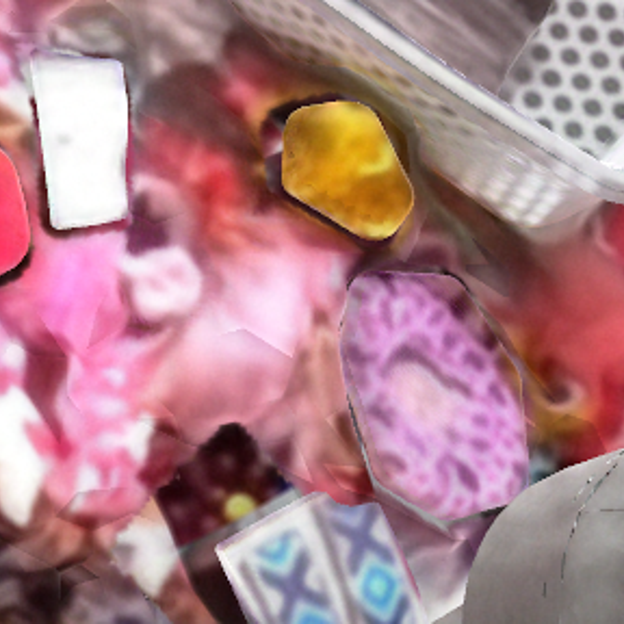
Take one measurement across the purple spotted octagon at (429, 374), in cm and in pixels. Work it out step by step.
Actual span ≈ 9.8 cm
Edge pixels: (399, 273), (472, 513)
Span in the image = √((472 − 399)² + (513 − 273)²) = 251 px
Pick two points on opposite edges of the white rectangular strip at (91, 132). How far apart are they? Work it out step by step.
Actual span ≈ 3.3 cm
Edge pixels: (41, 139), (127, 128)
Span in the image = √((127 − 41)² + (139 − 128)²) = 87 px
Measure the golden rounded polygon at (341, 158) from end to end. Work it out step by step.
Actual span ≈ 5.6 cm
Edge pixels: (286, 124), (413, 202)
Span in the image = √((413 − 286)² + (202 − 124)²) = 149 px
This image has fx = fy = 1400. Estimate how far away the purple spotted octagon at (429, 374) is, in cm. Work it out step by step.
Distance from the camera = focal length × actual span ÷ span in the image = 1400 × 9.8 ÷ 251 = 54.7 cm
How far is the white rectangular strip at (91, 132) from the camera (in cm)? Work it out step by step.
Distance from the camera = focal length × actual span ÷ span in the image = 1400 × 3.3 ÷ 87 = 53.1 cm
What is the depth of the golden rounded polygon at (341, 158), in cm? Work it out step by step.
Distance from the camera = focal length × actual span ÷ span in the image = 1400 × 5.6 ÷ 149 = 52.6 cm
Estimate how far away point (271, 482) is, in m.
0.497
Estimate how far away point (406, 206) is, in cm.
52.3
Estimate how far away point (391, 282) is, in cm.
54.1
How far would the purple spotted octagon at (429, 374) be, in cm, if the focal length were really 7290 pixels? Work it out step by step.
Distance from the camera = focal length × actual span ÷ span in the image = 7290 × 9.8 ÷ 251 = 284.6 cm
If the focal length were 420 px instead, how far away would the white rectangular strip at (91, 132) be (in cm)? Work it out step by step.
Distance from the camera = focal length × actual span ÷ span in the image = 420 × 3.3 ÷ 87 = 15.9 cm
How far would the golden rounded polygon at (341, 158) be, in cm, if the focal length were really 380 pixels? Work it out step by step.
Distance from the camera = focal length × actual span ÷ span in the image = 380 × 5.6 ÷ 149 = 14.3 cm
